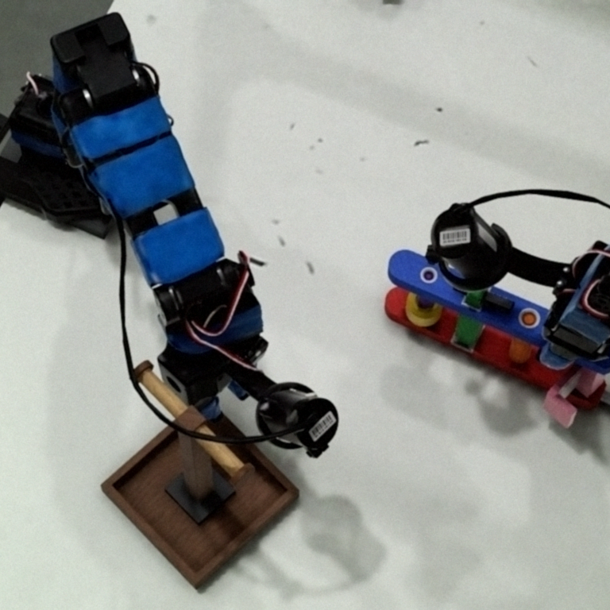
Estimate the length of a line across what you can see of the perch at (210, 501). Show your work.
Actual size ≈ 10.2 cm
Edges: (152, 438), (248, 543)
Size in pixels = √((248 - 152)² + (543 - 438)²) = 142 px
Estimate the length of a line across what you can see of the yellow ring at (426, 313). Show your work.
Actual size ≈ 2.6 cm
Edges: (406, 305), (438, 319)
Size in pixels = √((438 - 406)² + (319 - 305)²) = 35 px
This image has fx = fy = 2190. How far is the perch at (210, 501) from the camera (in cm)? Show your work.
Distance from the camera = focal length × actual size / size in pixels = 2190 × 10.2 / 142 = 157.3 cm
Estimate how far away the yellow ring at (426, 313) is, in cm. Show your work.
Distance from the camera = focal length × actual size / size in pixels = 2190 × 2.6 / 35 = 162.7 cm
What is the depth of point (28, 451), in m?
1.58
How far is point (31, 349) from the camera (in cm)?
160.7
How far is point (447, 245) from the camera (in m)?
1.39
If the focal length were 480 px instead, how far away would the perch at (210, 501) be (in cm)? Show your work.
Distance from the camera = focal length × actual size / size in pixels = 480 × 10.2 / 142 = 34.5 cm
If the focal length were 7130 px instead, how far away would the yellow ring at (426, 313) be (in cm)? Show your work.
Distance from the camera = focal length × actual size / size in pixels = 7130 × 2.6 / 35 = 529.7 cm
